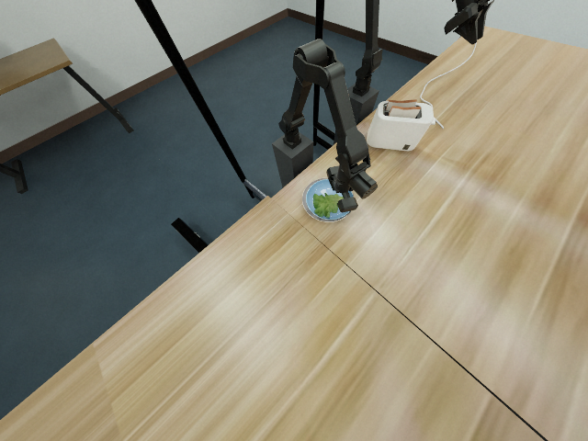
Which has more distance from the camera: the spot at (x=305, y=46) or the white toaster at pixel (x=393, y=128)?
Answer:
white toaster at pixel (x=393, y=128)
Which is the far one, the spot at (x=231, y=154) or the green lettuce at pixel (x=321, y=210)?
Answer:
spot at (x=231, y=154)
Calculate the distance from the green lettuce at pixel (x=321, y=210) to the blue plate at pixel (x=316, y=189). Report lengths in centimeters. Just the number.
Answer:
10.8
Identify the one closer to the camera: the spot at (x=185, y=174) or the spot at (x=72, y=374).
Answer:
spot at (x=72, y=374)
